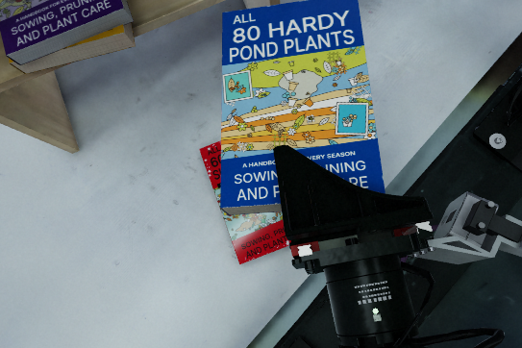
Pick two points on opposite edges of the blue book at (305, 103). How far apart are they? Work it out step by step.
Actual span ≈ 12.9 cm
Endpoints: (221, 116), (370, 94)
Span in pixels = √((370 - 221)² + (116 - 94)²) = 151 px
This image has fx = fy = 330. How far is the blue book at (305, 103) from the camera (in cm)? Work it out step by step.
Distance = focal length · actual span / span in pixels = 330 · 12.9 / 151 = 28.2 cm
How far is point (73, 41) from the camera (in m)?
0.350
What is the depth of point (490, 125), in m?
0.522
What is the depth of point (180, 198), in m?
0.556
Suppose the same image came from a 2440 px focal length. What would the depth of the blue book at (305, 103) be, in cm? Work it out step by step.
Distance = focal length · actual span / span in pixels = 2440 · 12.9 / 151 = 208.5 cm
